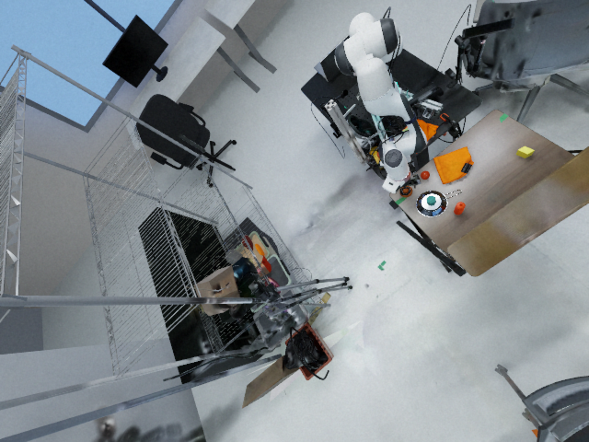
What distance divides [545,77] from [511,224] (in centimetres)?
100.4

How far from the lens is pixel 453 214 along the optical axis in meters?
1.209

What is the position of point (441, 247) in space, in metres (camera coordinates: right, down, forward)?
(0.678, 0.121, 1.198)

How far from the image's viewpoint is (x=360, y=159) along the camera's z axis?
1.425 m

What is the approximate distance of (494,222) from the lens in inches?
40.05

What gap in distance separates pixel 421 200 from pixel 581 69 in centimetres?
107.1

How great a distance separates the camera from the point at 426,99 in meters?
1.359

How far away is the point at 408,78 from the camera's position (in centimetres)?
149.9

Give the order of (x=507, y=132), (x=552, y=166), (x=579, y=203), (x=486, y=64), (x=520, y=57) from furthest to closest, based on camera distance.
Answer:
1. (x=486, y=64)
2. (x=520, y=57)
3. (x=507, y=132)
4. (x=552, y=166)
5. (x=579, y=203)

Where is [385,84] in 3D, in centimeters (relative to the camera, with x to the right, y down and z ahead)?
(30.7, -46.2, 87.6)

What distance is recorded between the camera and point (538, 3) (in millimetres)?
1001

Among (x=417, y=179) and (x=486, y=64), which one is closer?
(x=417, y=179)

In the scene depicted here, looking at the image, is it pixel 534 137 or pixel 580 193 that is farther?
pixel 534 137

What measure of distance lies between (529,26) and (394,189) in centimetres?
90.8

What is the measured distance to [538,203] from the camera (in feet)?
3.173

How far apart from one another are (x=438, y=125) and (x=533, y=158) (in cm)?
42.4

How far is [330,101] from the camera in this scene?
1.072 meters

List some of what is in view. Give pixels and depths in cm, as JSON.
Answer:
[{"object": "cable basket", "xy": [309, 342], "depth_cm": 182.3}, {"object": "orange folded cloth", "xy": [456, 163], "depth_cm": 124.1}, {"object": "steel pan", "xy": [421, 209], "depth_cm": 126.5}]
